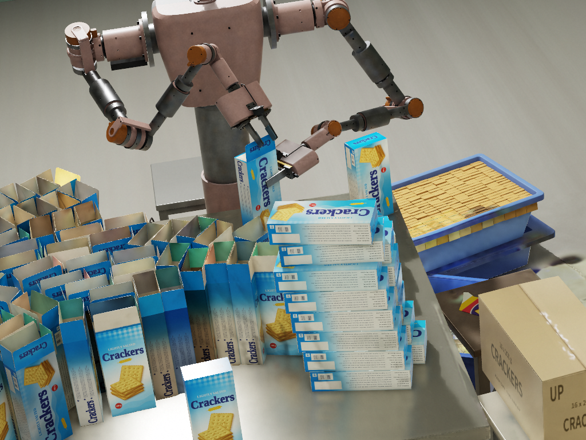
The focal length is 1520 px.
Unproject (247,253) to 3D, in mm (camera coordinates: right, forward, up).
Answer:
(-115, 3825, -84)

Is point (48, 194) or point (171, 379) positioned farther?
point (48, 194)

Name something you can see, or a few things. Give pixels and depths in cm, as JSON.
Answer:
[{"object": "open box", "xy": [66, 176], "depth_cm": 427.7}, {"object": "cracker box", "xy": [359, 252], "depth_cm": 356.5}]

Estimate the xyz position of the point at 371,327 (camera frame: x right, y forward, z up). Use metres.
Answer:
(0.186, 3.625, -0.256)

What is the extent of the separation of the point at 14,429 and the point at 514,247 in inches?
94.07

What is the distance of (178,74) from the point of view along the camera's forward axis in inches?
177.21

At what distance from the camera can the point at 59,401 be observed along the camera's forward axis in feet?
11.867

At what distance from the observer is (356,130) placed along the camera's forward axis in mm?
4541

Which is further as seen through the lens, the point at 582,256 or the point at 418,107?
the point at 582,256

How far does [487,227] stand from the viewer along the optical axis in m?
5.419

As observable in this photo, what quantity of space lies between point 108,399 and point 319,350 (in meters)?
0.531

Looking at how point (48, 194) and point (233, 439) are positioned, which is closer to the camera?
point (233, 439)

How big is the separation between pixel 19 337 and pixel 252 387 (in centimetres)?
59.8

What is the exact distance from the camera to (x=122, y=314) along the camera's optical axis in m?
3.593

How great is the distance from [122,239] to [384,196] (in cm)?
89.9

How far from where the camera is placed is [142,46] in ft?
14.763

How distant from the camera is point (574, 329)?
149.36 inches

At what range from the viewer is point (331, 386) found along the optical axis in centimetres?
371.5
